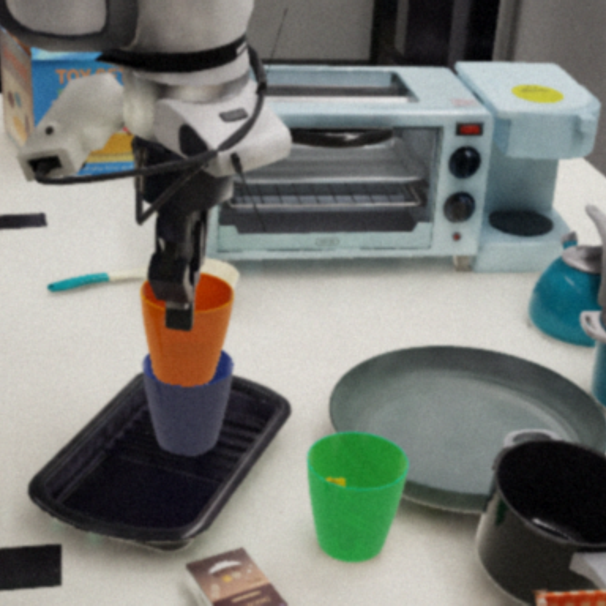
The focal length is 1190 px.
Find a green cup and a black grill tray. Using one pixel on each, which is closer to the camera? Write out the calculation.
Green cup: pixel (343, 515), depth ≈ 89.0 cm
Black grill tray: pixel (168, 497), depth ≈ 98.0 cm
Compare the depths: 89.0 < 98.0
Closer to the camera: green cup
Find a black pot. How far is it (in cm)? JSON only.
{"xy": [564, 490], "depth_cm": 94.3}
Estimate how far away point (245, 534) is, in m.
0.948
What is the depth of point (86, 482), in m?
0.993
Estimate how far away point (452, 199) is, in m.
1.352
